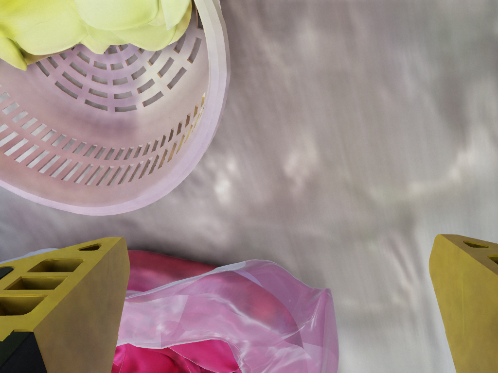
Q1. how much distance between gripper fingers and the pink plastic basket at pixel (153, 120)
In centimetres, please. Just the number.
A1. 20.3

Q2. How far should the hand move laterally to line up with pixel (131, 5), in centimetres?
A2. 7.1 left

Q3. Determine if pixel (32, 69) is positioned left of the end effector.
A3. Yes

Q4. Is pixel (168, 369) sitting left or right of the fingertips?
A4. left

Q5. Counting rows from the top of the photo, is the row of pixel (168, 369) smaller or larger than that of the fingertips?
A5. Larger

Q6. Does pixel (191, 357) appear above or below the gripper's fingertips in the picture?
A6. Below

